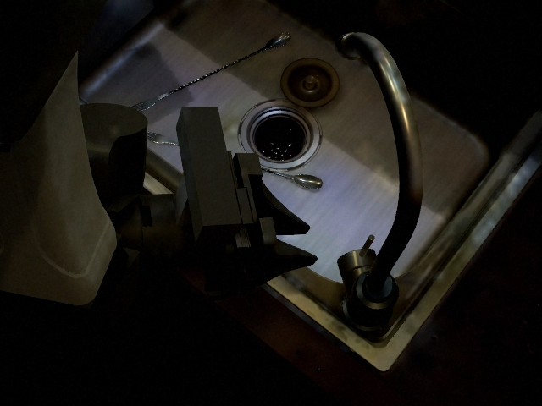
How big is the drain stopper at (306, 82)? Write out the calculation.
Actual size ≈ 8.1 cm
Edges: (280, 82), (339, 82)
Size in pixels = 339 - 280 = 59 px
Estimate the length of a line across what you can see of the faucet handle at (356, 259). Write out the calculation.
Actual size ≈ 3.8 cm
Edges: (339, 272), (372, 248)
Size in pixels = sqrt((372 - 339)^2 + (272 - 248)^2) = 41 px
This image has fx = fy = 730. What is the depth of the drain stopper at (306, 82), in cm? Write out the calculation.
Depth = focal length * actual size / size in pixels = 730 * 8.1 / 59 = 100.2 cm
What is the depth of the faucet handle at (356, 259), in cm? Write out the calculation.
Depth = focal length * actual size / size in pixels = 730 * 3.8 / 41 = 67.7 cm
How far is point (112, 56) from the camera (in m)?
1.022
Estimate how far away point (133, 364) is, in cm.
145.2
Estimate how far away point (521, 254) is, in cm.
73.1
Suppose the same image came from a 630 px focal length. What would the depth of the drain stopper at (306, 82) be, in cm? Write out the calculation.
Depth = focal length * actual size / size in pixels = 630 * 8.1 / 59 = 86.5 cm
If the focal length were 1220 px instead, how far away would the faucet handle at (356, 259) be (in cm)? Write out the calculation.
Depth = focal length * actual size / size in pixels = 1220 * 3.8 / 41 = 113.1 cm
